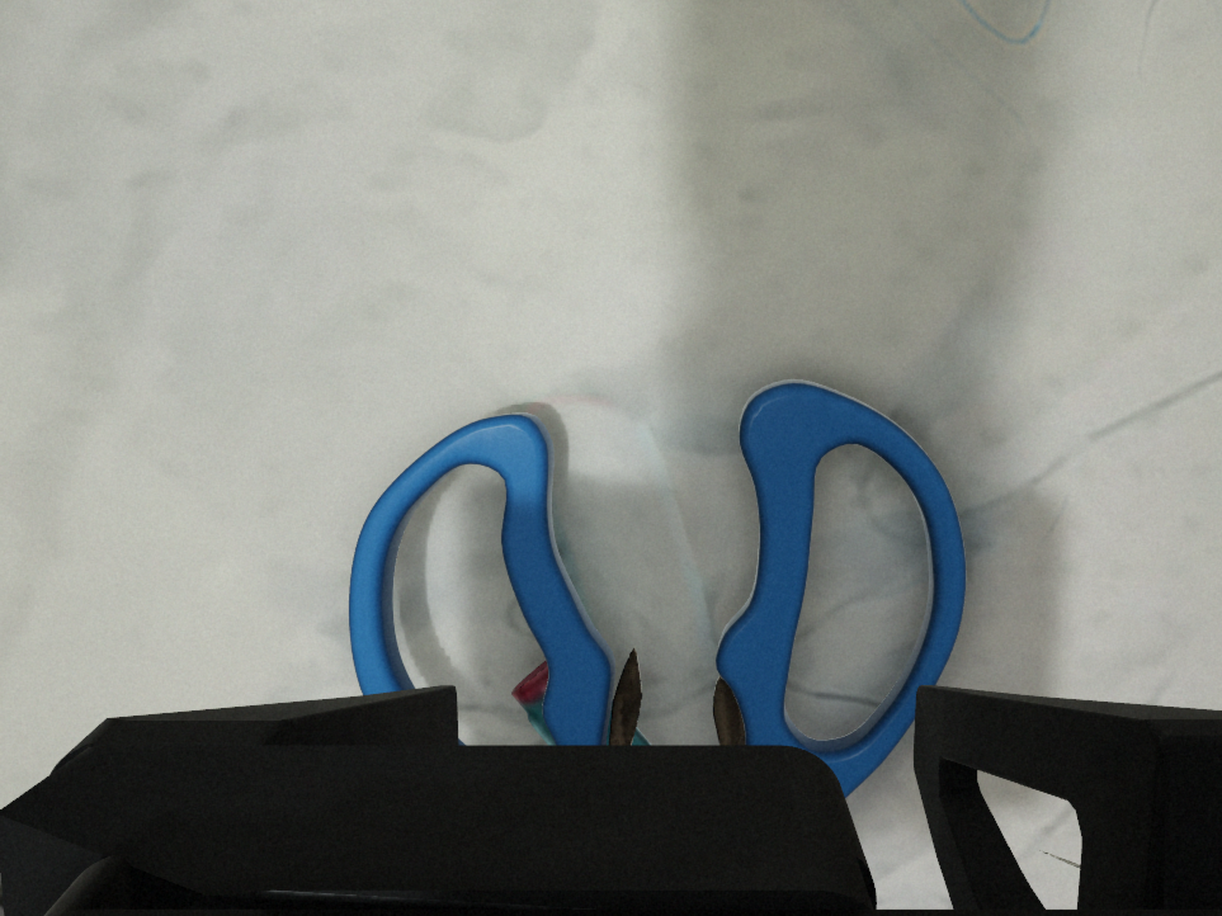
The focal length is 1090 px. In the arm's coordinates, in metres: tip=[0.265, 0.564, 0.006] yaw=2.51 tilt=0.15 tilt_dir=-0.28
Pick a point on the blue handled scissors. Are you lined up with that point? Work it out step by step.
Blue handled scissors: at (777, 431)
Spot straight below the gripper: (719, 579)
Offset right in the picture ~ 0.012 m
Offset up in the picture ~ 0.037 m
Picture right, in the arm's axes = (cos(yaw), sin(yaw)) = (cos(2.51), sin(2.51)) = (-0.807, 0.590)
Picture up, in the arm's axes = (-sin(yaw), cos(yaw)) = (-0.590, -0.807)
Move = offset right * picture right + offset up * picture up = 0.012 * (-0.807, 0.590) + 0.037 * (-0.590, -0.807) = (-0.032, -0.023) m
Goal = tip + move = (0.265, 0.564) + (-0.032, -0.023) = (0.233, 0.541) m
Length of the move = sqrt((-0.032)**2 + (-0.023)**2) = 0.039 m
Lined up (within 0.02 m)? 0.039 >= 0.02, so no
